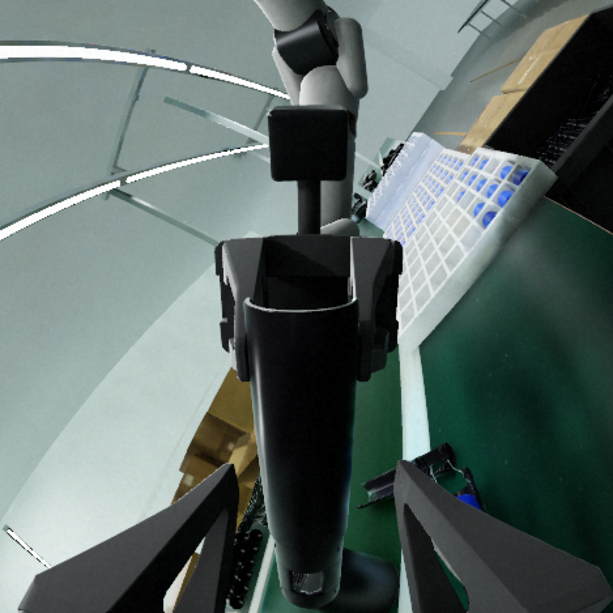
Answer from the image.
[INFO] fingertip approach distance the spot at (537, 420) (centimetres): 11.6
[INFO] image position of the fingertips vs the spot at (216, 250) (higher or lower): lower
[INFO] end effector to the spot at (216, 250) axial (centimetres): 9.8
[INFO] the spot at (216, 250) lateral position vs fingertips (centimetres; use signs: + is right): -5.3
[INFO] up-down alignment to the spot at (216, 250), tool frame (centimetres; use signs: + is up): 6.4
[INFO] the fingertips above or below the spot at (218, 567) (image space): above
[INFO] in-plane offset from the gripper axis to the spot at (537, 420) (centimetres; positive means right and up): [18.6, -6.5]
